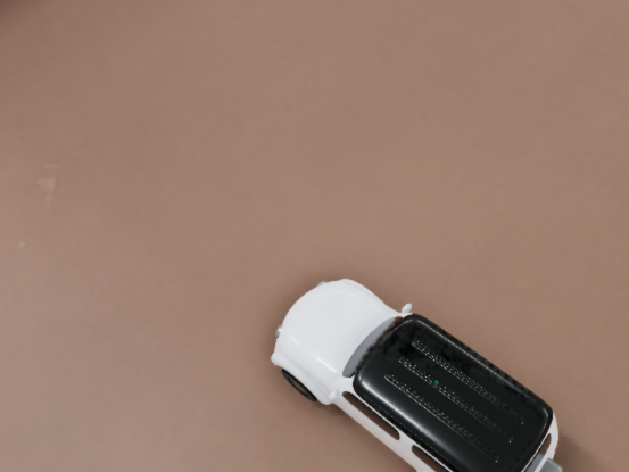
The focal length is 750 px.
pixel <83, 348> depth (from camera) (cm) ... 36
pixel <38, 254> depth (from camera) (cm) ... 39
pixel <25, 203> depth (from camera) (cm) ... 40
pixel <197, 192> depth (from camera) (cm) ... 39
